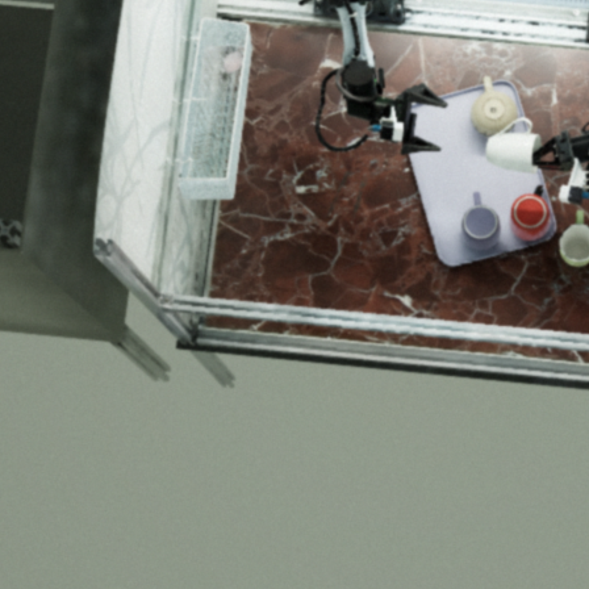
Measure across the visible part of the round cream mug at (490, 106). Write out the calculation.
Physical size ≈ 10.0 cm
Endpoints: (472, 125), (504, 93)
Size in the image = √((504 - 472)² + (125 - 93)²) = 45 px
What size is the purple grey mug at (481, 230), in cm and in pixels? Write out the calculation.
Physical size ≈ 10.3 cm
Endpoints: (481, 203), (481, 249)
Size in the image = 249 - 203 = 46 px
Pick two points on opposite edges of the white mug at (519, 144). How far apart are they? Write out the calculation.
Physical size ≈ 11.6 cm
Endpoints: (487, 140), (540, 147)
Size in the image = √((540 - 487)² + (147 - 140)²) = 53 px
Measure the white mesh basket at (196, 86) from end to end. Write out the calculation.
Physical size ≈ 37.3 cm
Endpoints: (204, 199), (226, 21)
Size in the image = √((226 - 204)² + (199 - 21)²) = 179 px
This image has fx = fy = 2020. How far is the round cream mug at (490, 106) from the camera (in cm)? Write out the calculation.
Depth = focal length · physical size / size in the image = 2020 · 10.0 / 45 = 448.9 cm
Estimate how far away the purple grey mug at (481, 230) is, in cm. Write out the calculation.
Depth = focal length · physical size / size in the image = 2020 · 10.3 / 46 = 452.3 cm
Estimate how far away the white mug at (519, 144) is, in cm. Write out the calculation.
Depth = focal length · physical size / size in the image = 2020 · 11.6 / 53 = 442.1 cm
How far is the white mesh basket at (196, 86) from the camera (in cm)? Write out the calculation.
Depth = focal length · physical size / size in the image = 2020 · 37.3 / 179 = 420.9 cm
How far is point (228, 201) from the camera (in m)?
4.447
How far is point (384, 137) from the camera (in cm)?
408.8
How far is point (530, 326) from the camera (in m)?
4.367
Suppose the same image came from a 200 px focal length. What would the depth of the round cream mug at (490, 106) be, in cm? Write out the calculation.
Depth = focal length · physical size / size in the image = 200 · 10.0 / 45 = 44.4 cm
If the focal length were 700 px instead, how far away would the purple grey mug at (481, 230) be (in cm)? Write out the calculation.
Depth = focal length · physical size / size in the image = 700 · 10.3 / 46 = 156.7 cm
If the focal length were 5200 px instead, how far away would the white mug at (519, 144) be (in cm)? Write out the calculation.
Depth = focal length · physical size / size in the image = 5200 · 11.6 / 53 = 1138.1 cm
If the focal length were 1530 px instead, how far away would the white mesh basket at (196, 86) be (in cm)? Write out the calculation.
Depth = focal length · physical size / size in the image = 1530 · 37.3 / 179 = 318.8 cm
